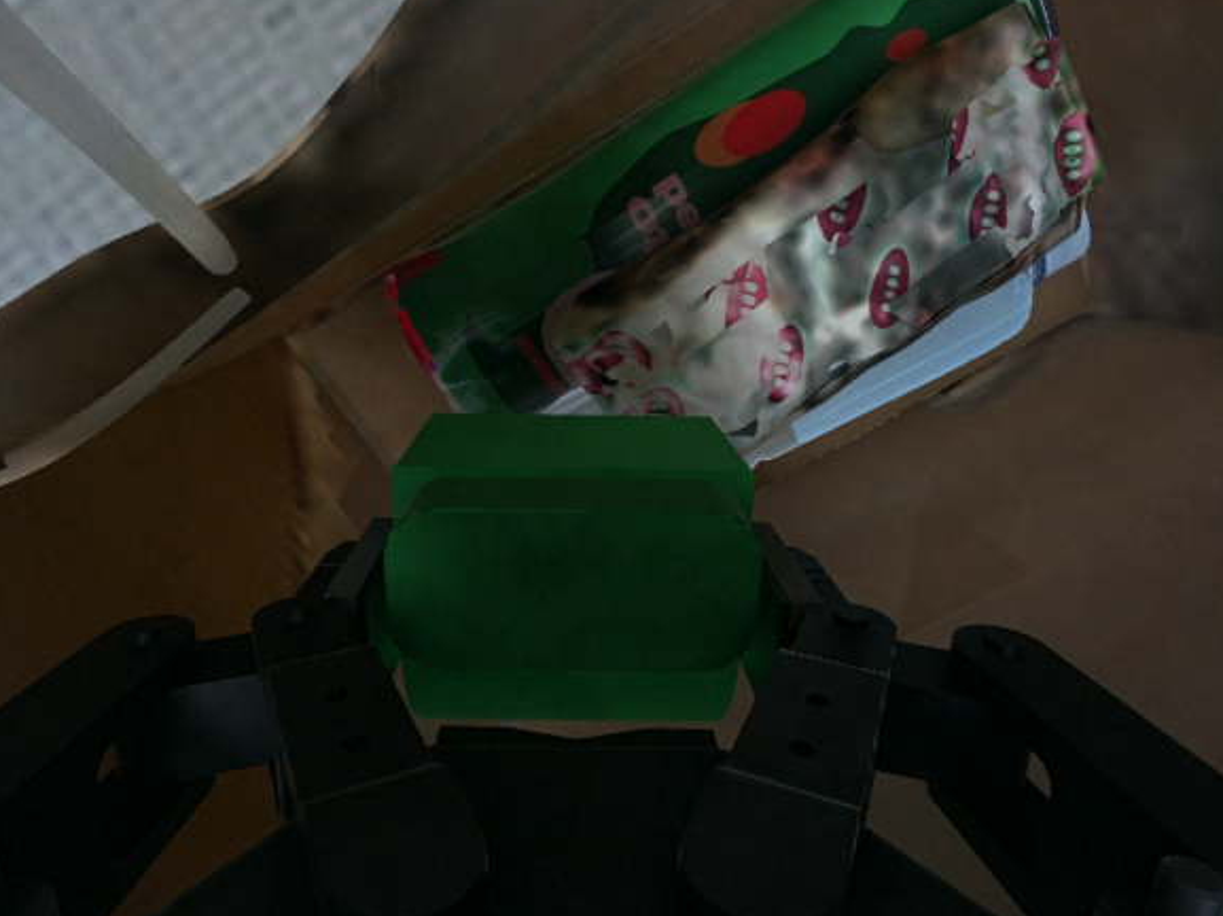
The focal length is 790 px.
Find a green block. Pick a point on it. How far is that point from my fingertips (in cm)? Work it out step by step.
Where the fingertips would meet: at (571, 568), depth: about 15.5 cm
Green block: at (662, 539), depth: about 12.0 cm
Forward = object depth - fingertip depth = 12.0 - 15.5 = -3.5 cm
Right of the fingertips: about 1.4 cm
Down from the fingertips: about -0.9 cm
Total distance = sqrt(forward^2 + right^2 + down^2) = sqrt((-3.5)^2 + 1.4^2 + (-0.9)^2) = 3.9 cm
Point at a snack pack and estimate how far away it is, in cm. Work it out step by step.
Position in the image: (910, 215)
Opposite edges: (784, 161), (913, 341)
Span in the image = sqrt((913 - 784)^2 + (341 - 161)^2) = 221 px
True span: about 6.2 cm
Depth = focal length * true span / span in the image = 790 * 6.2 / 221 = 22.2 cm
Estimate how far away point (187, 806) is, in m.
0.10
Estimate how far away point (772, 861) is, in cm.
5.9
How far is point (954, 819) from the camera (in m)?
0.11
